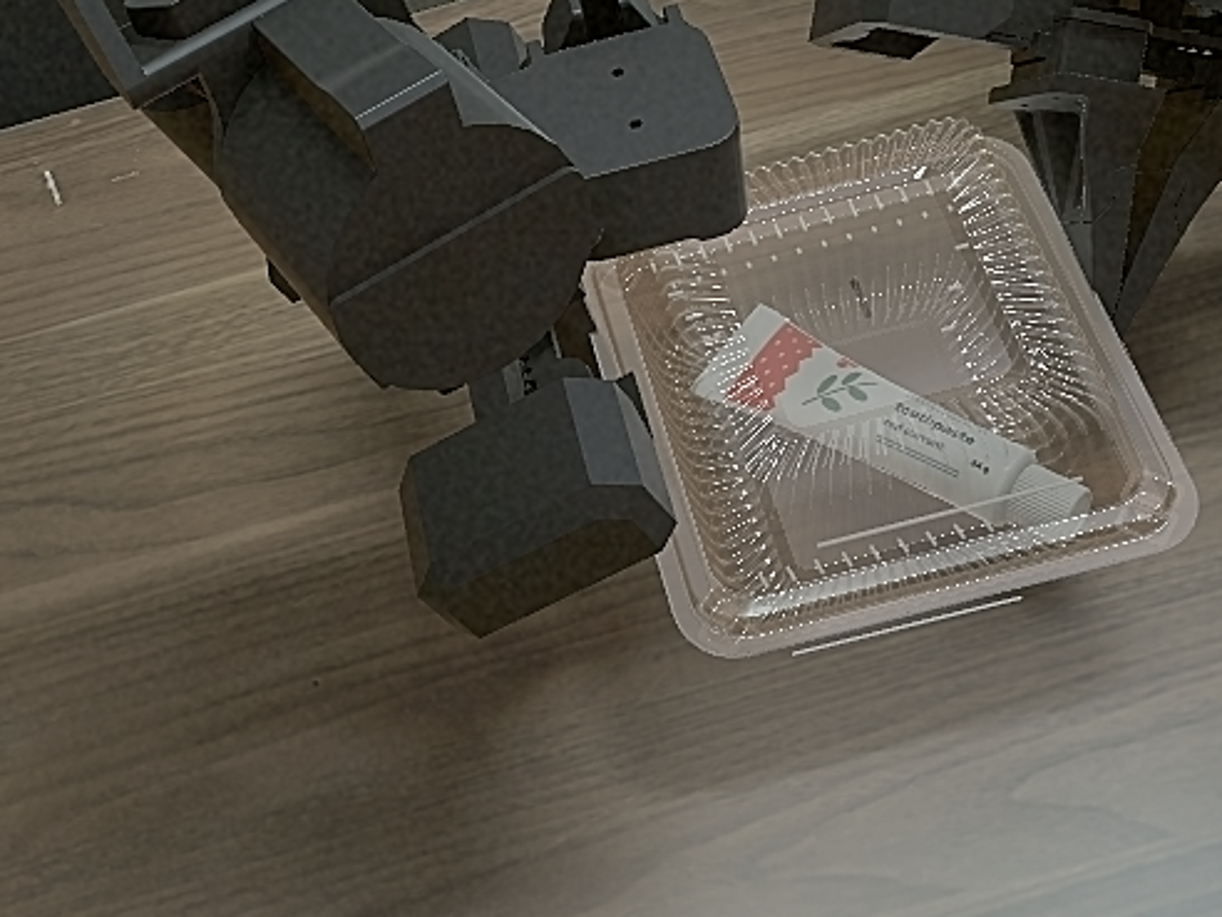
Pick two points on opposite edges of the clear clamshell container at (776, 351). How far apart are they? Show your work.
Real size ≈ 13.6 cm
Edges: (816, 154), (953, 615)
Size in pixels = √((953 - 816)² + (615 - 154)²) = 481 px
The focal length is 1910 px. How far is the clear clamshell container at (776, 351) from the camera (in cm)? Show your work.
Distance from the camera = focal length × real size / size in pixels = 1910 × 13.6 / 481 = 54.0 cm
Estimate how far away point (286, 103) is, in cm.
37.7
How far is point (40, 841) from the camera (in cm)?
56.4
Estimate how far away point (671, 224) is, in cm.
46.7
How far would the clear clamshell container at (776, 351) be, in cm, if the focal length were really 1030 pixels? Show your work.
Distance from the camera = focal length × real size / size in pixels = 1030 × 13.6 / 481 = 29.1 cm
